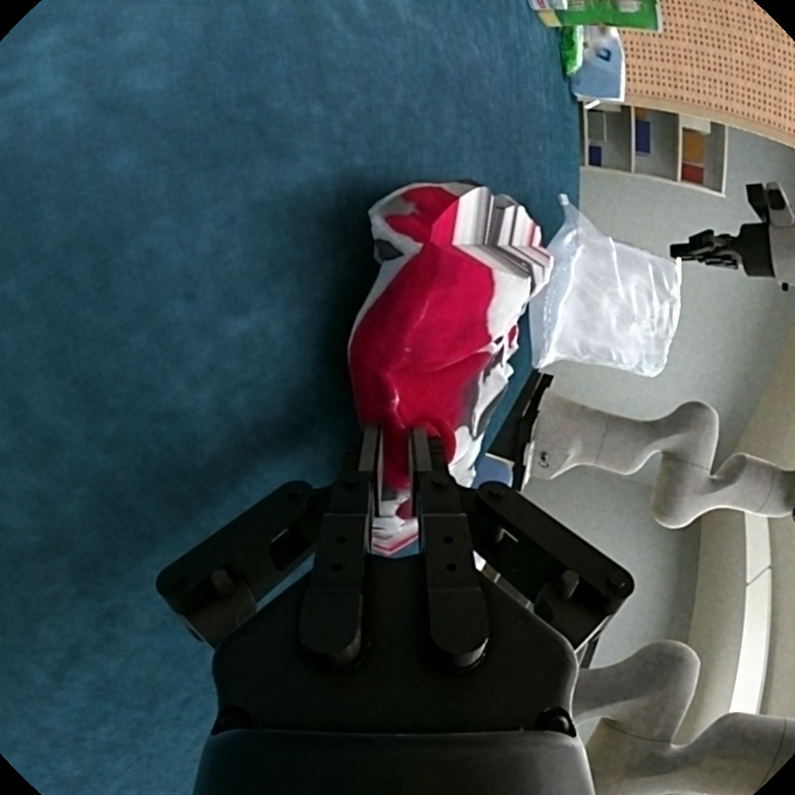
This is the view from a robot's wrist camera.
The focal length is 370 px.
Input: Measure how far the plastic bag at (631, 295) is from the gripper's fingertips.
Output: 0.371 metres in a straight line.
